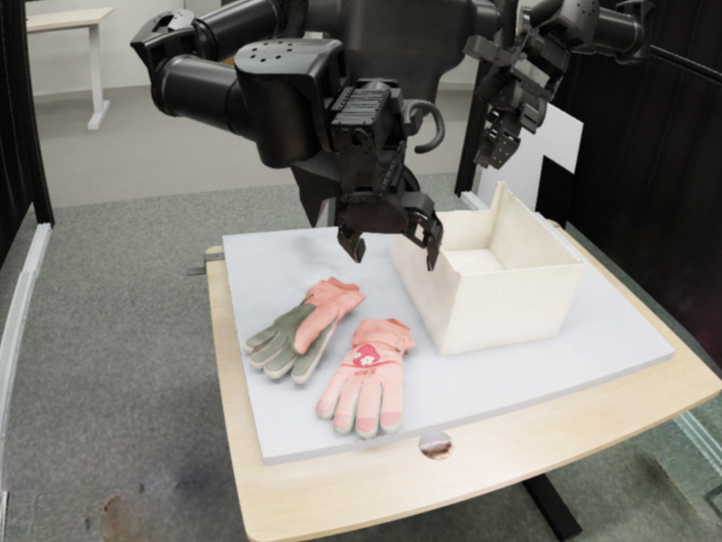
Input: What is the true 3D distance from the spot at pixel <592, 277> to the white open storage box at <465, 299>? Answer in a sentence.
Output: They're about 16.4 inches apart.
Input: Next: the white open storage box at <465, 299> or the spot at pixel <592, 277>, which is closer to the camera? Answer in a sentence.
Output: The white open storage box at <465, 299> sits closer.
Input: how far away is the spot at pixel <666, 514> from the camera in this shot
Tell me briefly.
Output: Somewhere near 44.7 inches.
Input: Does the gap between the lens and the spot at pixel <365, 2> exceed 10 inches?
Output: yes
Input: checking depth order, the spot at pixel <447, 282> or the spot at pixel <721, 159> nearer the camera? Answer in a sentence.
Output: The spot at pixel <447, 282> sits closer.
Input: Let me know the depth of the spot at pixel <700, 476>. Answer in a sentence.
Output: It's about 48.4 inches away.
